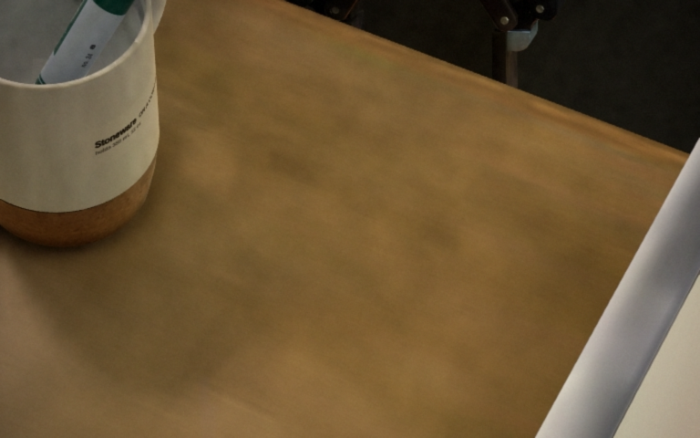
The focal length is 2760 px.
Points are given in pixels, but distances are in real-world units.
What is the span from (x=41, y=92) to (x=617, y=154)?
281 millimetres

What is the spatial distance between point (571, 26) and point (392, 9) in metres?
0.153

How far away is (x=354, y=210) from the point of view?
124.3cm

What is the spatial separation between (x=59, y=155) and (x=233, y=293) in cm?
10.3

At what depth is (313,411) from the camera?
1.175 m

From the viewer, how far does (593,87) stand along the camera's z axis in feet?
7.605

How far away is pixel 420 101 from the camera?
4.208ft

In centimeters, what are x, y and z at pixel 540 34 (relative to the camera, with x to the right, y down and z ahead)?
(16.3, -15.7, 235.4)

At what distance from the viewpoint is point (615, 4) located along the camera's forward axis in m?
2.377

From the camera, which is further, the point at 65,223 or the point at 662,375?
the point at 65,223

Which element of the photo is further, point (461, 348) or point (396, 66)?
point (396, 66)

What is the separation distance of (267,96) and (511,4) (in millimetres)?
143

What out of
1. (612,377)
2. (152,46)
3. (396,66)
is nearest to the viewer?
(612,377)

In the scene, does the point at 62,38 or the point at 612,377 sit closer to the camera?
the point at 612,377

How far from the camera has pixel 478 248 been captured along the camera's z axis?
4.035ft

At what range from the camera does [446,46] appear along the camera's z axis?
2344 mm

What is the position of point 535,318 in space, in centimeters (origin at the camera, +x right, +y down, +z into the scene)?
(8.1, 4.4, 120.6)

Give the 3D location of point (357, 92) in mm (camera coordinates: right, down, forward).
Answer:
(4, -59, 1286)

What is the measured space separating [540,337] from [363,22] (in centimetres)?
25.8

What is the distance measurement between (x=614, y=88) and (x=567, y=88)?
0.040 m

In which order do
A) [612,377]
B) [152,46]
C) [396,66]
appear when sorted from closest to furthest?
[612,377] < [152,46] < [396,66]

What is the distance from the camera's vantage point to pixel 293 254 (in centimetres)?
122.7

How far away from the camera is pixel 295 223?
123.8 cm
